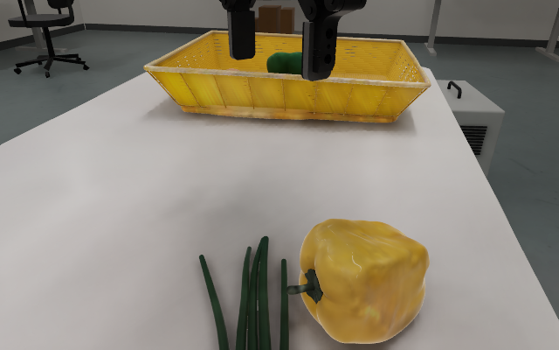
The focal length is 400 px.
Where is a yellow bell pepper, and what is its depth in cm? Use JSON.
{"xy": [358, 261], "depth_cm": 22.5}
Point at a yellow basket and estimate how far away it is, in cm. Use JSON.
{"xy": [357, 92], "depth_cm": 55.8}
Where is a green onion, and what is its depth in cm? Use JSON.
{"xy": [250, 299], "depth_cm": 27.3}
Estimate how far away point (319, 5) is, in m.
0.25
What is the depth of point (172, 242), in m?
0.35
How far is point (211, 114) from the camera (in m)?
0.63
